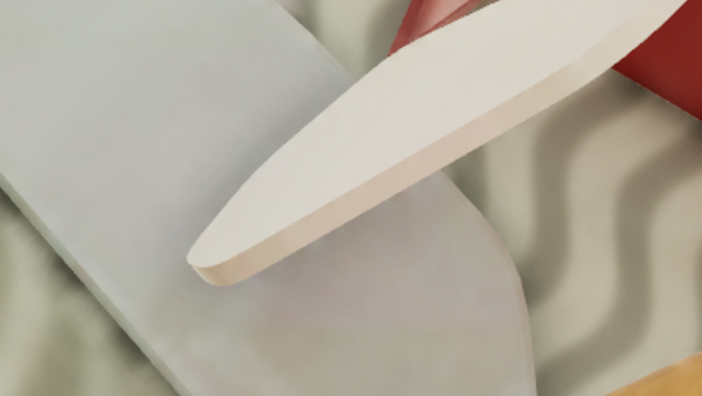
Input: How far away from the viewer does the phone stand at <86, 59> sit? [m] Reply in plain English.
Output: Somewhere near 0.950 metres.
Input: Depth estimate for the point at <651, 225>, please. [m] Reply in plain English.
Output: The depth is 0.985 metres.
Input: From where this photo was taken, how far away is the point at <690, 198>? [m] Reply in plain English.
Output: It's 0.990 metres away.
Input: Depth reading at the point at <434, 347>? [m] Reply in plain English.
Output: 0.958 metres.
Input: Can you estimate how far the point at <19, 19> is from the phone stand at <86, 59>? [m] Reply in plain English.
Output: roughly 0.013 metres
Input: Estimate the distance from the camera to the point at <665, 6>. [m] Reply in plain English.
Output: Maybe 0.865 metres.
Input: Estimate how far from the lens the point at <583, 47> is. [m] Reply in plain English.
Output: It's 0.866 metres away.
